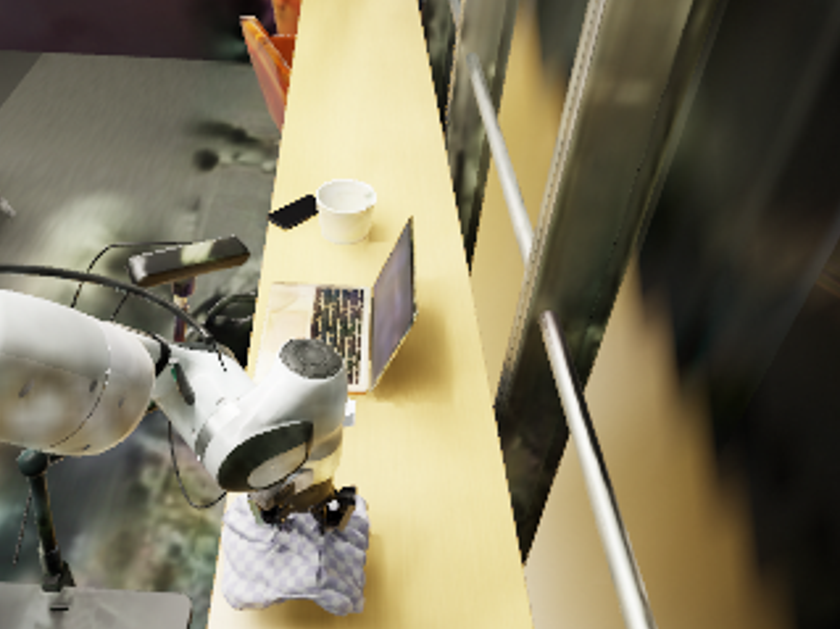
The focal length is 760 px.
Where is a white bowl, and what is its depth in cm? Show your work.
Location: (341, 217)
Endpoints: (318, 211), (373, 211)
Apparent size = 373 − 318 = 55 px
Real size ≈ 12.4 cm
Distance from the camera = focal length × real size ÷ apparent size = 760 × 12.4 ÷ 55 = 171.3 cm
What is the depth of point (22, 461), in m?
0.945
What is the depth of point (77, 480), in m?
2.082
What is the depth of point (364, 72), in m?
2.493
